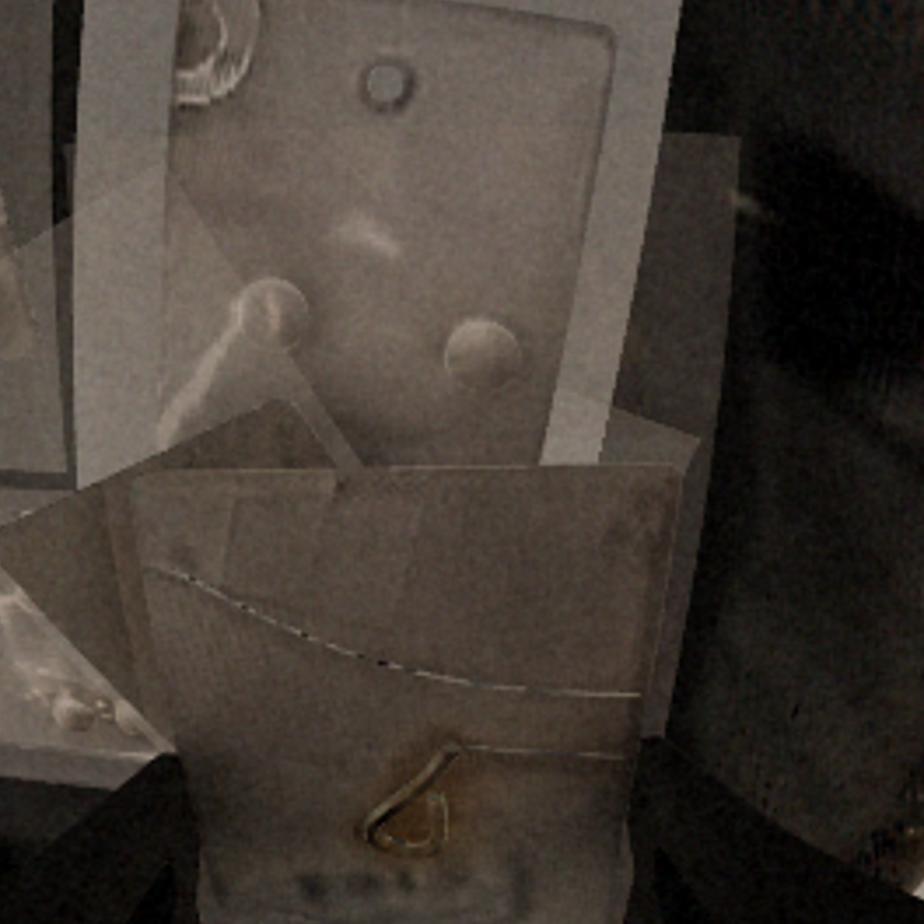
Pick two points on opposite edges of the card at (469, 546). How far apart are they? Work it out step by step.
Physical span ≈ 6.3 cm
Edge pixels: (112, 546), (699, 546)
Span in pixels = 699 - 112 = 587 px
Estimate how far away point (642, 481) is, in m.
0.088
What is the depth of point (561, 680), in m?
0.097
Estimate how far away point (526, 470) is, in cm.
8.7
